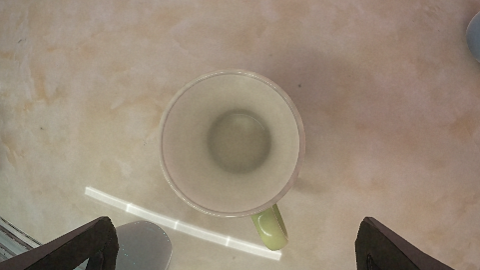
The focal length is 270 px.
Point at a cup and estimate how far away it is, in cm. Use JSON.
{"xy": [240, 126], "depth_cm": 24.0}
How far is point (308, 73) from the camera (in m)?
0.24
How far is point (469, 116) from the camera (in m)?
0.25
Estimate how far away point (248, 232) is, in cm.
25.5
